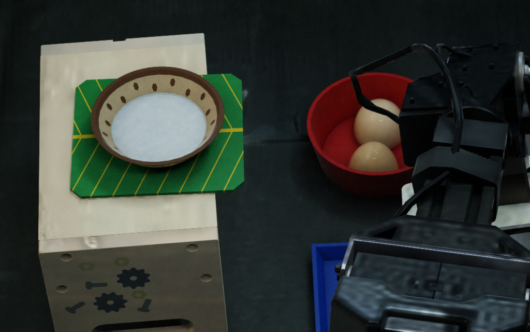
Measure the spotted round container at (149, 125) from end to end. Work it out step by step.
Physical size ~ 9.7 cm
Edges: (90, 116), (224, 116)
Size in pixels = 224 - 90 = 134 px
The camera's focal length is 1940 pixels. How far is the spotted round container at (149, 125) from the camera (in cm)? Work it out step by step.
Distance from the camera = focal length * physical size / size in pixels = 1940 * 9.7 / 134 = 140.4 cm
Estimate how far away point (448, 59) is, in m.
1.26
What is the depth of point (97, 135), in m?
1.40
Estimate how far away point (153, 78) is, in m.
1.44
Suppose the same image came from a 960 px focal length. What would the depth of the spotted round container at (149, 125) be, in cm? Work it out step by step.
Distance from the camera = focal length * physical size / size in pixels = 960 * 9.7 / 134 = 69.5 cm
